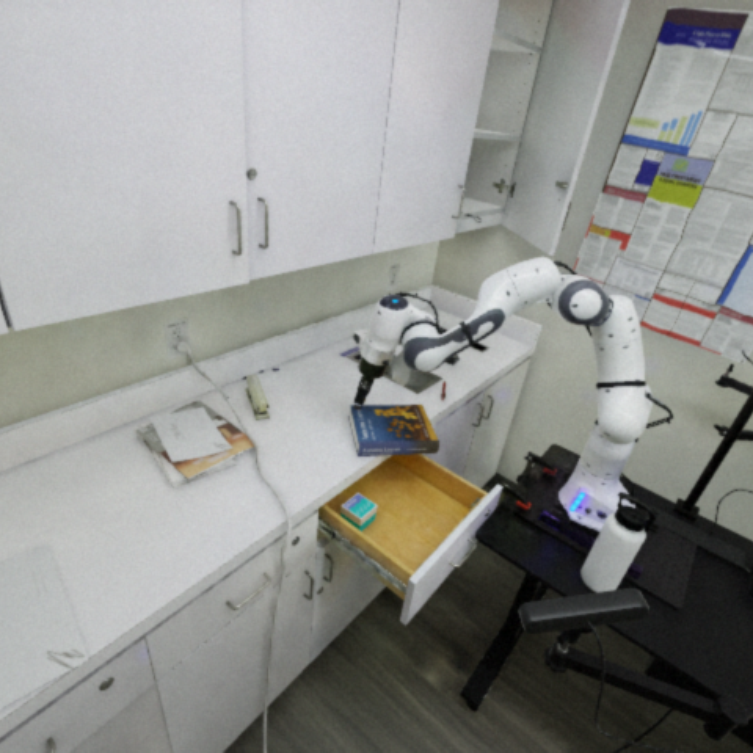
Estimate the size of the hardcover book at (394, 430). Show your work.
Physical size ≈ 24.6 cm
Edge pixels: (351, 430), (434, 430)
Size in the image = 434 − 351 = 83 px
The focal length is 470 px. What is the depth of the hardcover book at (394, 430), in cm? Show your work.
Distance = focal length × physical size / size in the image = 470 × 24.6 / 83 = 139.3 cm
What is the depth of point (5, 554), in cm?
94.2
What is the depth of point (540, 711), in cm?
163.0
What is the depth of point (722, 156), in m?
1.527
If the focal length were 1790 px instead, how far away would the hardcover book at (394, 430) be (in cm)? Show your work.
Distance = focal length × physical size / size in the image = 1790 × 24.6 / 83 = 530.5 cm
